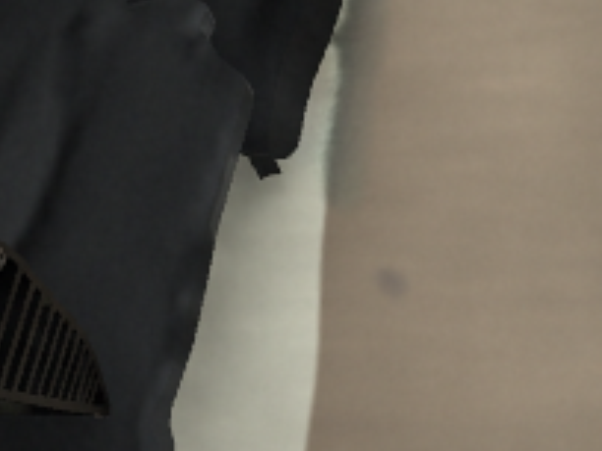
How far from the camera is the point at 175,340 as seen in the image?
0.19m

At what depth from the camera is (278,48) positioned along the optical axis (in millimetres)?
237

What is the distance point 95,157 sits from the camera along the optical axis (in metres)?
0.21

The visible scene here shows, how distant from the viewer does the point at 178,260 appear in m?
0.20

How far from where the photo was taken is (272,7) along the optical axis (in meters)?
0.24

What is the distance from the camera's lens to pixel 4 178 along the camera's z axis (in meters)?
0.21

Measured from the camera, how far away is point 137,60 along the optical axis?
212 mm

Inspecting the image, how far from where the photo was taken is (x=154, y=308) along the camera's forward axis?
0.635ft
